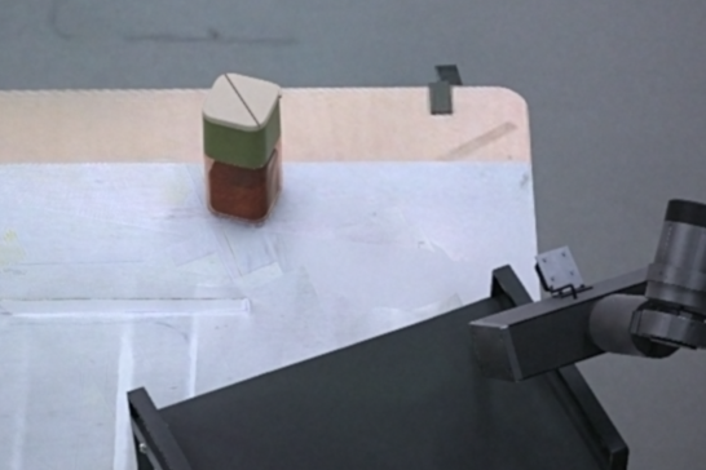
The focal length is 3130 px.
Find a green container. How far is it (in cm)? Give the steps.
Location: (243, 138)
Endpoints: (241, 74), (243, 223)
Apparent size = √((243 - 241)² + (223 - 74)²) = 149 px
Physical size ≈ 13.8 cm
Depth = focal length · physical size / apparent size = 3130 · 13.8 / 149 = 289.9 cm
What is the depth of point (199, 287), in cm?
275.5
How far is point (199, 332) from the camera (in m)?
2.719
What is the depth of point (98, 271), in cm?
277.2
